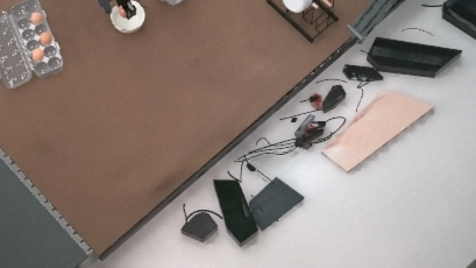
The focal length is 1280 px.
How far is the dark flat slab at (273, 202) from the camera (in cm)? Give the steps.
True span ≈ 11.2 cm
Endpoints: (263, 188), (283, 215)
Span in the image = √((283 − 263)² + (215 − 188)²) = 34 px
Depth = focal length × true span ÷ span in the image = 1280 × 11.2 ÷ 34 = 421.6 cm
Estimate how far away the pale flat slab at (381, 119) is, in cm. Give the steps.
True span ≈ 36.4 cm
Endpoints: (329, 159), (411, 97)
Span in the image = √((411 − 329)² + (159 − 97)²) = 103 px
Depth = focal length × true span ÷ span in the image = 1280 × 36.4 ÷ 103 = 452.3 cm
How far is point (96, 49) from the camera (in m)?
4.472
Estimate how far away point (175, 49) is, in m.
4.443
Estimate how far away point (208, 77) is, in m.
4.384
